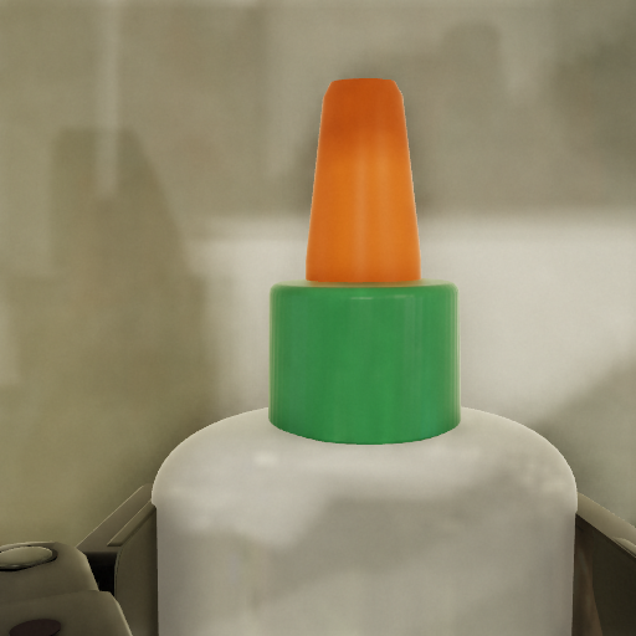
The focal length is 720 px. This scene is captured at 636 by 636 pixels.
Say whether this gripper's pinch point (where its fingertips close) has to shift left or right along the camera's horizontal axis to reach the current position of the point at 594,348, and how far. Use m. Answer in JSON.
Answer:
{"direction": "right", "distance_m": 0.043}

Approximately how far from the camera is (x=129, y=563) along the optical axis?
8.4 centimetres

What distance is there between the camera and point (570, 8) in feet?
0.437

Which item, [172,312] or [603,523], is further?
[172,312]

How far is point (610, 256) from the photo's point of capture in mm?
130

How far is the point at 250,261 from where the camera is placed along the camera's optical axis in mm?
133

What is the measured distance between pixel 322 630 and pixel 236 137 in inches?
3.39

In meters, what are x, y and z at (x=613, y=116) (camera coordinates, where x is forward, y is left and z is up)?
(0.132, -0.054, 0.037)

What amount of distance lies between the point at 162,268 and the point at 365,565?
6.8 centimetres

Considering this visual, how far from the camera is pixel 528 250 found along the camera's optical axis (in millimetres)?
131

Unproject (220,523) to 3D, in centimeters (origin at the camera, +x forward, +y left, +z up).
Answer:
(9.2, 1.2, -2.6)

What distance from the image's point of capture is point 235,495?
9.1 centimetres

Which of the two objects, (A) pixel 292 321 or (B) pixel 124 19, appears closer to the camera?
(A) pixel 292 321

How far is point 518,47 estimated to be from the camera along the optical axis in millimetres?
133

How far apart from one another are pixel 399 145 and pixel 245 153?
0.152 ft

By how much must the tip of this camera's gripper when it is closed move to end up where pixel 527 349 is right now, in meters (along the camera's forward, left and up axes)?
(0.010, -0.031, 0.031)

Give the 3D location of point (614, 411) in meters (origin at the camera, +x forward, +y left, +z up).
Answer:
(0.129, -0.053, -0.017)

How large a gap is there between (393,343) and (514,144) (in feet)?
0.204

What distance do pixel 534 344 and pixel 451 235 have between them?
0.025 meters

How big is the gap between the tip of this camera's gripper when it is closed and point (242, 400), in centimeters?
3.2

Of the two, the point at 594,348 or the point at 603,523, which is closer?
the point at 603,523

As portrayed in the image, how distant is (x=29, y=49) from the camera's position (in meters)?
0.136

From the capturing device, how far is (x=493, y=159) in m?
0.132

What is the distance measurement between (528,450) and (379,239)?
1.34 inches
